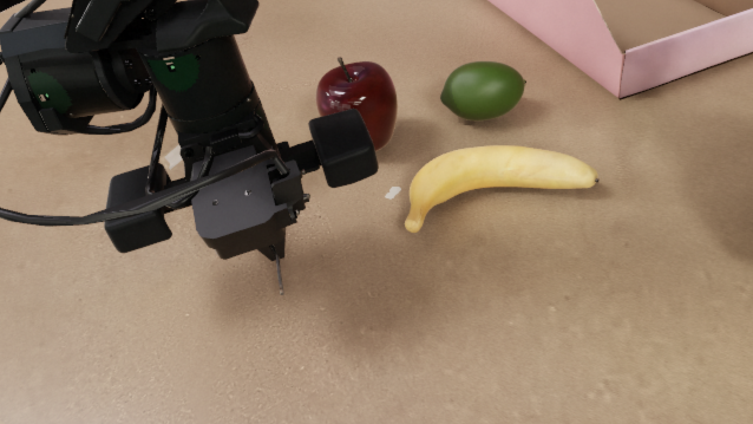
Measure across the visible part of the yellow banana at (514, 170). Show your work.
Actual size ≈ 13.8 cm
Opposite edges: (409, 198), (572, 155)
Size in pixels = √((572 − 409)² + (198 − 155)²) = 169 px
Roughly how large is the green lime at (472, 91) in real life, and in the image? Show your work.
Actual size ≈ 7.9 cm
Opposite edges: (441, 91), (523, 91)
Size in pixels = 523 − 441 = 82 px
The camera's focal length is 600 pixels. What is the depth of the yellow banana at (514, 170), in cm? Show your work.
Distance from the camera = focal length × actual size ÷ size in pixels = 600 × 13.8 ÷ 169 = 49.0 cm
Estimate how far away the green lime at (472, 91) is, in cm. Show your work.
Distance from the camera = focal length × actual size ÷ size in pixels = 600 × 7.9 ÷ 82 = 57.8 cm
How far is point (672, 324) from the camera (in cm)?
40.1
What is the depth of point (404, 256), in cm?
47.5
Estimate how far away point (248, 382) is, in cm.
40.5
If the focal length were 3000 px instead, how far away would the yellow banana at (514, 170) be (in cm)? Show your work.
Distance from the camera = focal length × actual size ÷ size in pixels = 3000 × 13.8 ÷ 169 = 245.0 cm
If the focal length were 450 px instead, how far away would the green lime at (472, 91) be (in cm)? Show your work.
Distance from the camera = focal length × actual size ÷ size in pixels = 450 × 7.9 ÷ 82 = 43.4 cm
